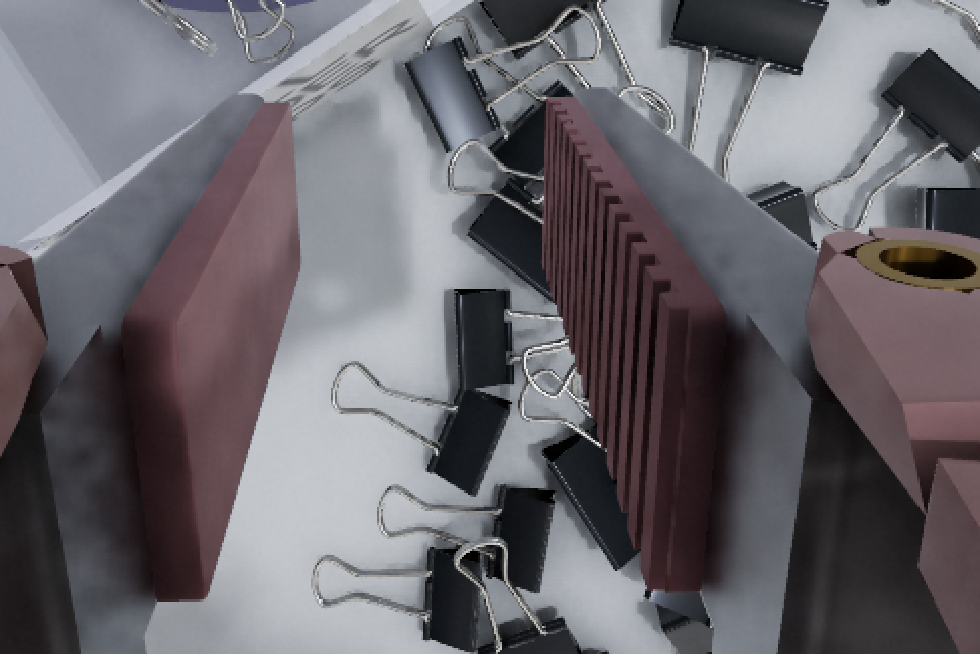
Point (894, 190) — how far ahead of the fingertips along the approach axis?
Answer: approx. 7.9cm
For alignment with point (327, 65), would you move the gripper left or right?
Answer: left
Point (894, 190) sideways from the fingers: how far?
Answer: 9.2cm to the right
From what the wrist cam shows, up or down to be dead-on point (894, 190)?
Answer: down
